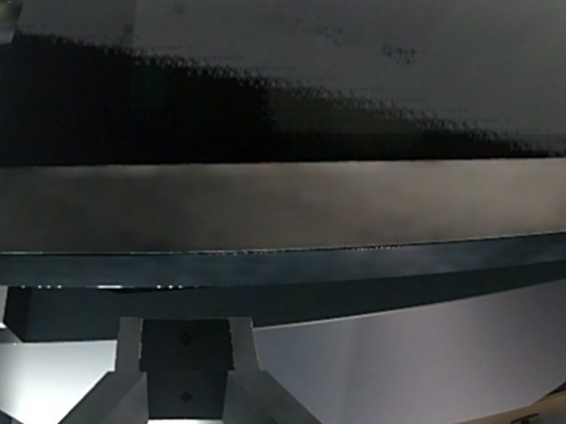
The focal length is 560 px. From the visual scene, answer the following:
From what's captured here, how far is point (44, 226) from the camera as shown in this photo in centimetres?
20.9

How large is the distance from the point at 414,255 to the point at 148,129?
0.436 ft

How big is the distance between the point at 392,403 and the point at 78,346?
31.9 centimetres

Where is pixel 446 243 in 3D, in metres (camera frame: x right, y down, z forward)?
(0.071, 0.014, 0.236)

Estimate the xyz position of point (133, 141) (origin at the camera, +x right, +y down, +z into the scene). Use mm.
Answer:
(-68, -32, 246)

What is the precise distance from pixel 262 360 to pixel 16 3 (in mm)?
347

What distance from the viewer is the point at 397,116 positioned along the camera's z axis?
281 mm

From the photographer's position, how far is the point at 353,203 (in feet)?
0.785

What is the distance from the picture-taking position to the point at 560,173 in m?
0.270

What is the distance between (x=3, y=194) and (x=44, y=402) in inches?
9.75

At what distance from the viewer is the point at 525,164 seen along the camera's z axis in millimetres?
269

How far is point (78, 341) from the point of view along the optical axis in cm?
28.5

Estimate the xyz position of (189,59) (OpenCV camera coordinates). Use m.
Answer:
(-0.048, -0.080, 0.282)

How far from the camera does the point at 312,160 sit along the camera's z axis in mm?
256

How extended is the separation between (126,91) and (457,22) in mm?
217

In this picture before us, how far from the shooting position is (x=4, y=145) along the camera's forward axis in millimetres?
233

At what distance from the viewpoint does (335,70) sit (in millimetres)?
293
